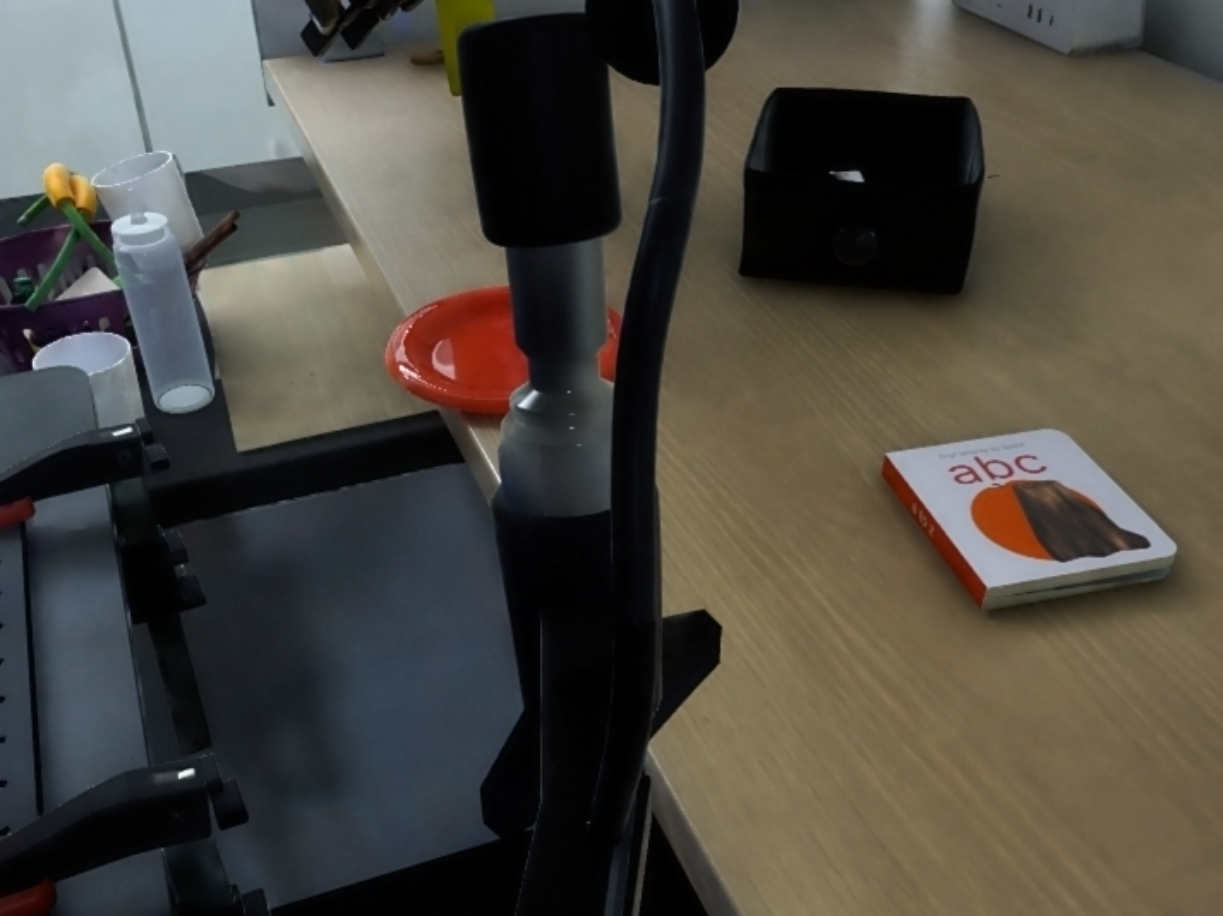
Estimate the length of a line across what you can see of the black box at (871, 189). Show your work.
Physical span: about 13.5 cm
Endpoints: (743, 181), (980, 197)
Span in pixels = sqrt((980 - 743)^2 + (197 - 181)^2) = 238 px
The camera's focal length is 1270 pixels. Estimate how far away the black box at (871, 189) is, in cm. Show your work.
Distance from the camera = focal length * physical span / span in pixels = 1270 * 13.5 / 238 = 72.0 cm
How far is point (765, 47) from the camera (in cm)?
116.7
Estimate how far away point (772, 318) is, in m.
0.73
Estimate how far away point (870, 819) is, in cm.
43.2
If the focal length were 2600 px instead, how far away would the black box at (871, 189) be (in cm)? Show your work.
Distance from the camera = focal length * physical span / span in pixels = 2600 * 13.5 / 238 = 147.5 cm
